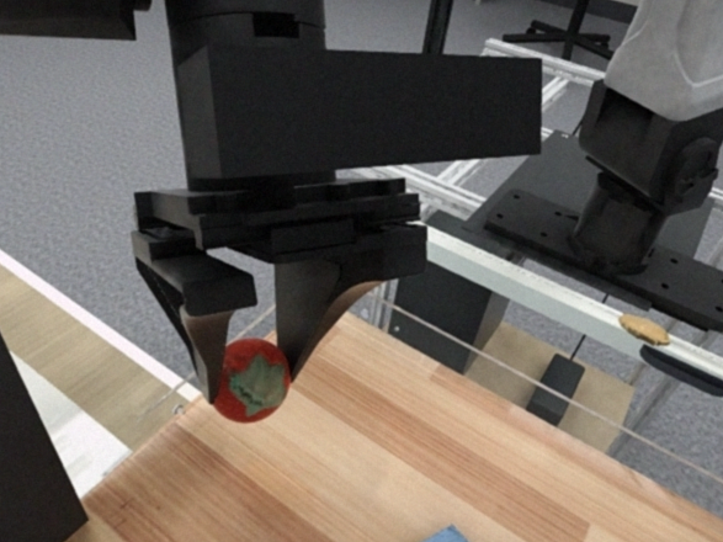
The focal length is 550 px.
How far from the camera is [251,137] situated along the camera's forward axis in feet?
0.37

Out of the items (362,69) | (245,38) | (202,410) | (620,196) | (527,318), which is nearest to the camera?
(362,69)

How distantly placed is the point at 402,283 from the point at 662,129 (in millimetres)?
637

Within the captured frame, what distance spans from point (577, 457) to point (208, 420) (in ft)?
0.72

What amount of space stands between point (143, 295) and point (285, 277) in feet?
3.47

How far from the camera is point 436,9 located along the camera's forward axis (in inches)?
25.57

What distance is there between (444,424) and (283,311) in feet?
0.44

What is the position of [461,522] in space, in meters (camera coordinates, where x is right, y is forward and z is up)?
(0.053, 0.293, -0.134)

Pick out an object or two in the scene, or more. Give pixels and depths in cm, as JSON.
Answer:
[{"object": "red strawberry", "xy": [240, 400], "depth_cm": 25.4}]

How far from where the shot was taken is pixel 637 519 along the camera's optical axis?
30.6 cm

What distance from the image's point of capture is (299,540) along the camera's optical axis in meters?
0.28

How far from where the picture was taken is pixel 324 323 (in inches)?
9.52

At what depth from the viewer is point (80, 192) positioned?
4.868 ft

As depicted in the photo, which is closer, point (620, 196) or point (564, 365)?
point (620, 196)

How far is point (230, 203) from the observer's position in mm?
168

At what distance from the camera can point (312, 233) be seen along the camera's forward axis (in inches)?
6.90

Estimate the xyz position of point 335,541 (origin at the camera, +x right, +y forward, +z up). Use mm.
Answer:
(-13, 278, -137)

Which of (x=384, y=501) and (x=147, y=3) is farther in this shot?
(x=384, y=501)
